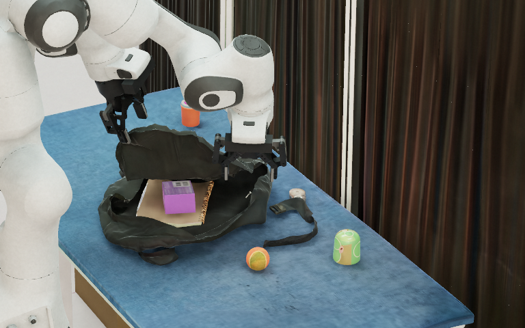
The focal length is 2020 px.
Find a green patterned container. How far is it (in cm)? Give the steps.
Position in the image: (340, 257)
Edge pixels: (333, 252), (360, 254)
Span in the image = √((360 − 333)² + (254 − 252)²) = 27 px
Physical span ≈ 5.4 cm
Distance = focal length × physical span ÷ span in the image = 2020 × 5.4 ÷ 27 = 404.0 cm
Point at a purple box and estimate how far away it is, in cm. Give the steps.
Position in the image: (176, 192)
Edge pixels: (162, 198), (194, 196)
Span in the image = √((194 − 162)² + (198 − 196)²) = 32 px
Physical span ≈ 6.6 cm
Distance = focal length × physical span ÷ span in the image = 2020 × 6.6 ÷ 32 = 416.6 cm
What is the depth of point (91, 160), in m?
4.474
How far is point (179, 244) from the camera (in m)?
4.088
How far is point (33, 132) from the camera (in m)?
3.672
